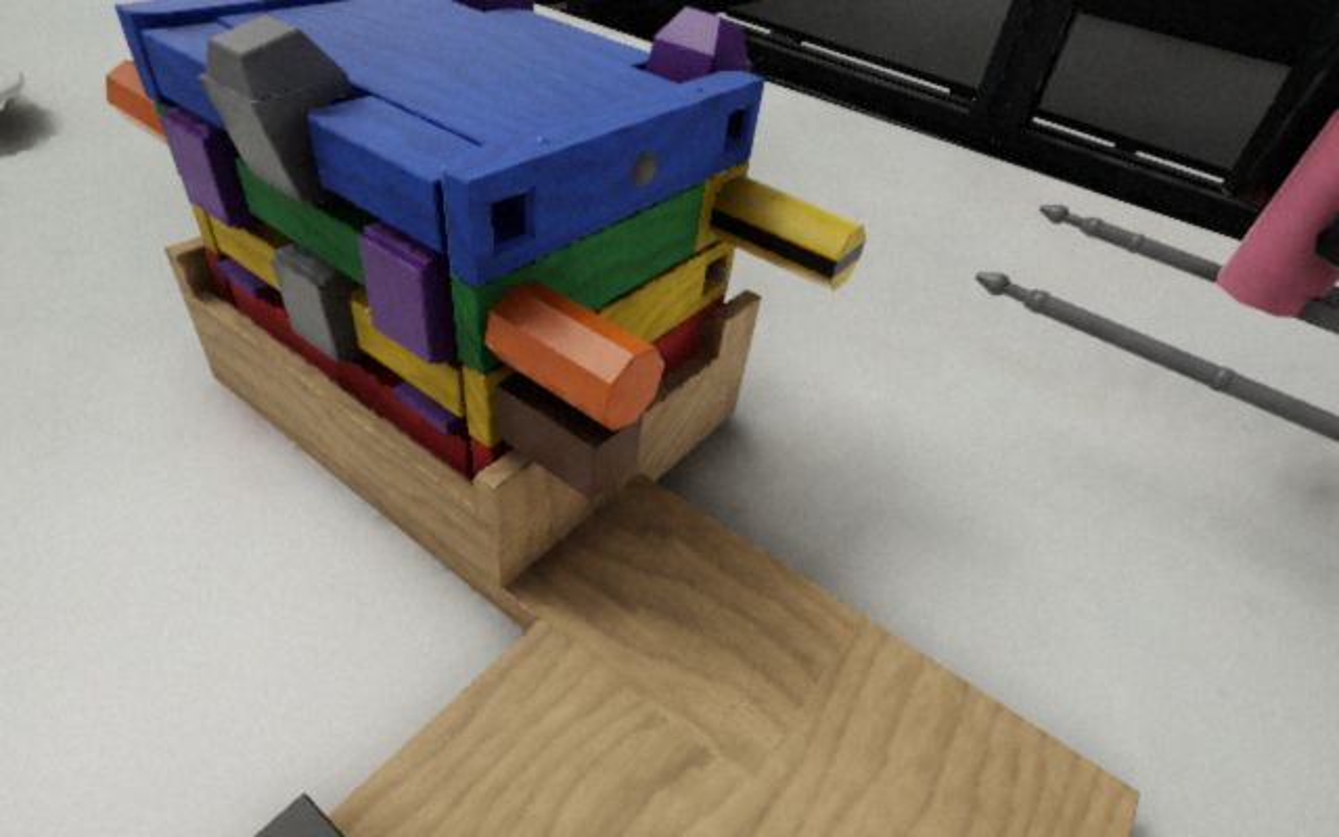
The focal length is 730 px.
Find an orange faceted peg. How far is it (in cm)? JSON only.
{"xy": [559, 363], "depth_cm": 9.4}
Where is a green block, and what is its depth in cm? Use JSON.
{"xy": [664, 224], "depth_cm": 12.5}
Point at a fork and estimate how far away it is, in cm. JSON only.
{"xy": [1266, 285], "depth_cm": 15.2}
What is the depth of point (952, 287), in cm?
24.6
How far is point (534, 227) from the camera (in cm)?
9.8
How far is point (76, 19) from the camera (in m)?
0.340
